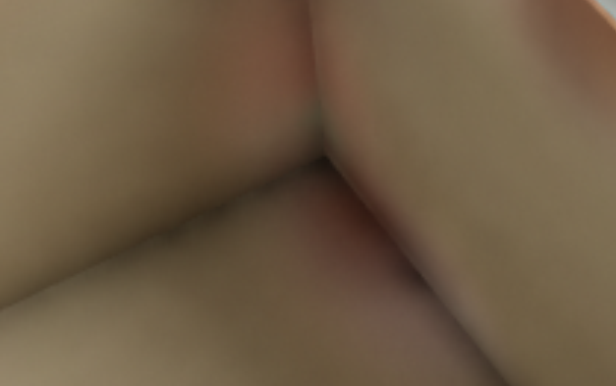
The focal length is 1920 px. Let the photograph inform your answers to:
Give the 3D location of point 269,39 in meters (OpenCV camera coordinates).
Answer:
(-0.009, -0.036, 0.453)

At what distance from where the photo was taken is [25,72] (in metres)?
0.415

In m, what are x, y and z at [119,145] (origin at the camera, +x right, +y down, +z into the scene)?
(-0.044, -0.011, 0.451)

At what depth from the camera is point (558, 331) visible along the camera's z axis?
41.0 cm

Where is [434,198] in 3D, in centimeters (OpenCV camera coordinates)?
(2.9, 0.1, 43.9)

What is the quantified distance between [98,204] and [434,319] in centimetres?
8.6

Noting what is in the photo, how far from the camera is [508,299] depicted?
428mm

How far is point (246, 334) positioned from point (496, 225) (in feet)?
0.274

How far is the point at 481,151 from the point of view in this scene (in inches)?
15.66

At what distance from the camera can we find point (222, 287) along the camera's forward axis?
0.476 metres

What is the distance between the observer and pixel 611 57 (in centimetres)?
32.2

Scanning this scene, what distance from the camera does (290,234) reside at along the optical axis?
0.486 m

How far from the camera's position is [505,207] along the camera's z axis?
402 mm

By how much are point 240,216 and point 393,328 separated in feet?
0.168

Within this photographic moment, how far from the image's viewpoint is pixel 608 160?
34.3 cm

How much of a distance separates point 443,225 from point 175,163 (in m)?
0.070
